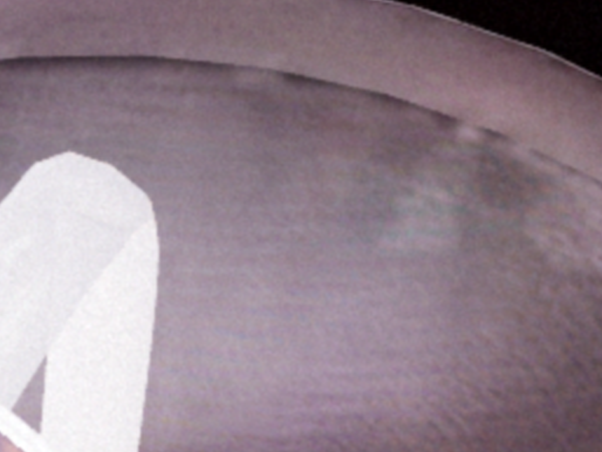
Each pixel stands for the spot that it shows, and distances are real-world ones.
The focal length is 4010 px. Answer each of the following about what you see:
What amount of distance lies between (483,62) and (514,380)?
7.5cm

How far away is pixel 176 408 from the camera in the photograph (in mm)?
708

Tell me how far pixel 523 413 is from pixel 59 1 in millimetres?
117

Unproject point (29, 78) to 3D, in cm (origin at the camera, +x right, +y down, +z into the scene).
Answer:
(-4.1, -2.2, 60.2)

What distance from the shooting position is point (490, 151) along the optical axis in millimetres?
601

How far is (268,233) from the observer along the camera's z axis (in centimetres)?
64.4

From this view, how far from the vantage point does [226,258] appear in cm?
65.5

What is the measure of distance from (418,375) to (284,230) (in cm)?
4.6

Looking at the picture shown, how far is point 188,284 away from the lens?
26.14 inches

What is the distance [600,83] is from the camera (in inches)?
23.79

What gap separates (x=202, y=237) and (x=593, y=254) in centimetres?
7.1

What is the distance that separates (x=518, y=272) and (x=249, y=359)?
0.074 metres

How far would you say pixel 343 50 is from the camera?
1.982ft

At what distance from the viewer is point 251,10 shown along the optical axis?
23.86 inches

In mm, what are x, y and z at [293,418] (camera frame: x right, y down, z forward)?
(-1, 34, 704)

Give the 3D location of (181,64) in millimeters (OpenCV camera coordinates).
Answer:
(-18, -24, 602)

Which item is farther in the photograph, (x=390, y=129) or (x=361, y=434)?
(x=361, y=434)

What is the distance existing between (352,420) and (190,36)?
116 mm

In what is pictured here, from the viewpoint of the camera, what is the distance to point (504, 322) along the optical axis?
2.114 ft

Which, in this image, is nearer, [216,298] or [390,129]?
[390,129]
